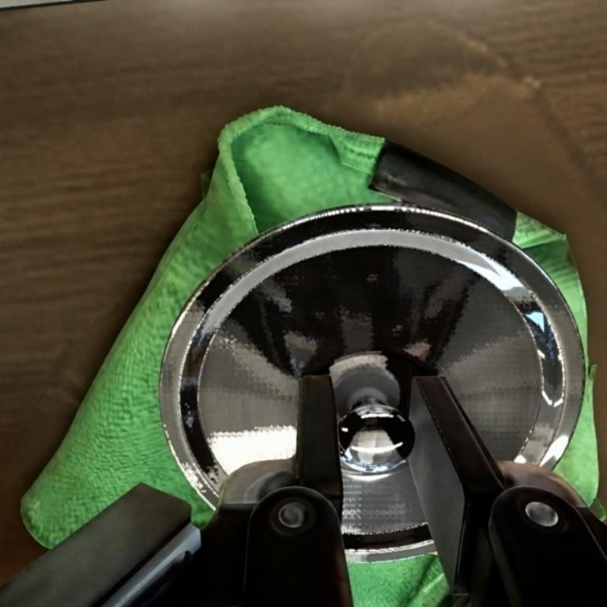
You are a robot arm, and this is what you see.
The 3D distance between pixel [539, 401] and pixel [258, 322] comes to 2.7 inches.
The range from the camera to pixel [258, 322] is 4.1 inches.
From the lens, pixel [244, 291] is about 4.0 inches away.
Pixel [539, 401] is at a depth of 4.4 inches.
